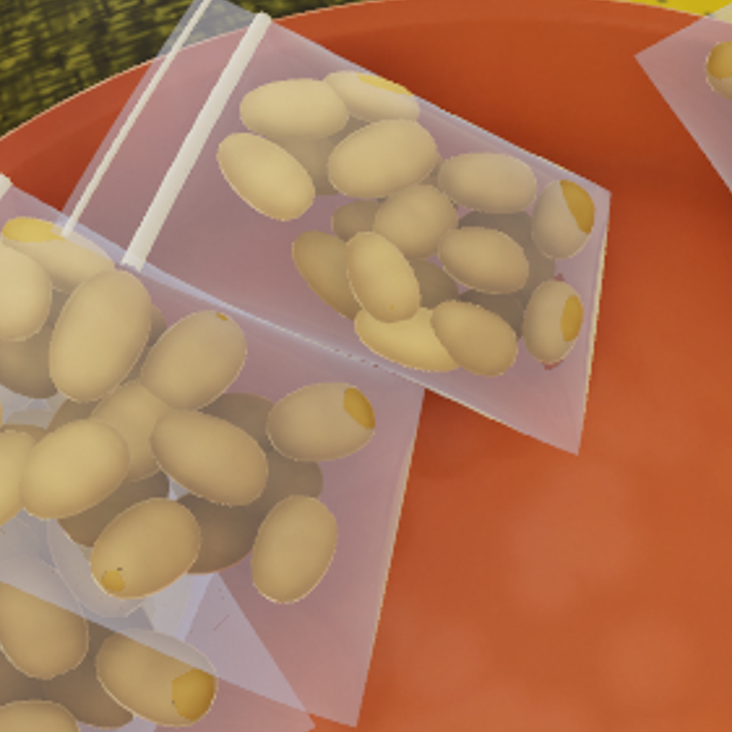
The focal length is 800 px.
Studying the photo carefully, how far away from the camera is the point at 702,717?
0.09 metres

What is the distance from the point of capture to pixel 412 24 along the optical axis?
122 millimetres

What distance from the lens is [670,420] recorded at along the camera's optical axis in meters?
0.12

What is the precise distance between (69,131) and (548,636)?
0.330 ft

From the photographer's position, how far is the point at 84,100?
0.378 ft

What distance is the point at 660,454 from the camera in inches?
4.42

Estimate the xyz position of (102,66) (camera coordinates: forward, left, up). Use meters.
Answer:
(0.159, 0.059, 0.064)

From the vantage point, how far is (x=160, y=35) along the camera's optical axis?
163 mm

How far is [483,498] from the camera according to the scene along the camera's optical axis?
0.11 m

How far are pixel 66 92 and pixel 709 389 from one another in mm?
140

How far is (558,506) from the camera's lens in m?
0.11

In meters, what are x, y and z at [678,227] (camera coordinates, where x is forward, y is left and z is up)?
(0.131, -0.055, 0.023)

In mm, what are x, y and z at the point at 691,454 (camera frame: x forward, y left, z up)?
(112, -48, -14)

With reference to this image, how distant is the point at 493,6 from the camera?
0.12 m
